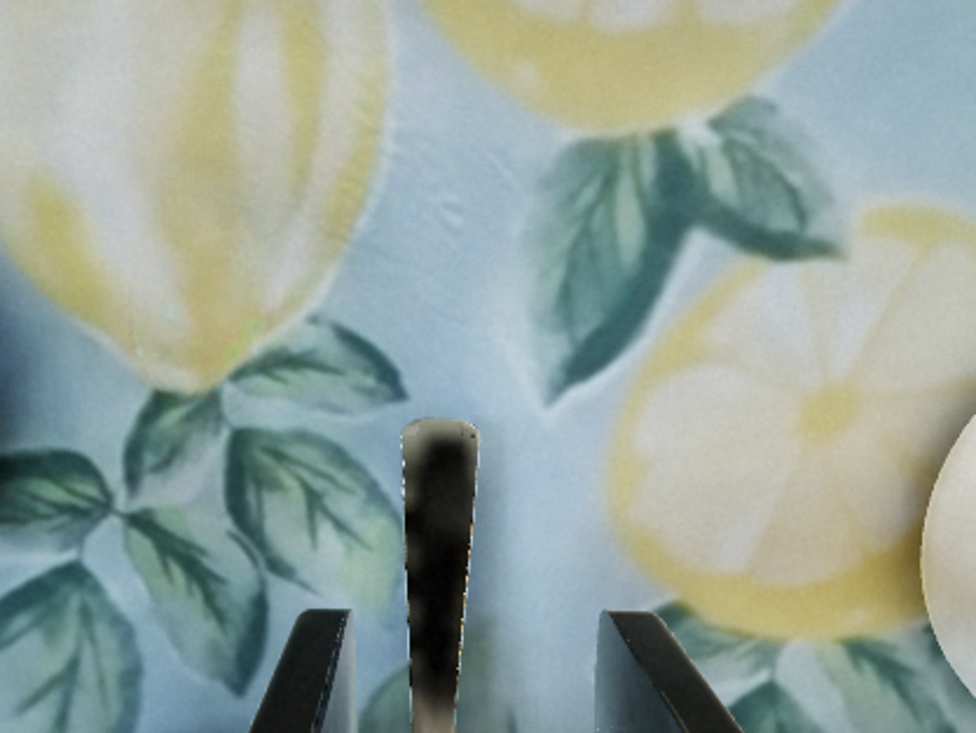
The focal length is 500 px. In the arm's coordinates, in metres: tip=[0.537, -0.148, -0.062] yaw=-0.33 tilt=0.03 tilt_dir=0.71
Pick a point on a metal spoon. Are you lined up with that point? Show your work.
Metal spoon: pixel (434, 507)
Where the gripper would land: (465, 583)
Offset right in the image ~ -0.006 m
Offset up in the image ~ 0.016 m
Image right, in the arm's axes = (cos(yaw), sin(yaw)) = (cos(-0.33), sin(-0.33)) = (0.946, -0.324)
Image up, in the arm's axes = (-sin(yaw), cos(yaw)) = (0.324, 0.946)
Move = offset right * image right + offset up * image up = -0.006 * (0.946, -0.324) + 0.016 * (0.324, 0.946) = (0.000, 0.017) m
New position = tip + move = (0.537, -0.148) + (0.000, 0.017) = (0.537, -0.131) m
Length of the move = sqrt(0.000**2 + 0.017**2) = 0.017 m
Lined up (within 0.02 m)? 0.017 < 0.02, so yes
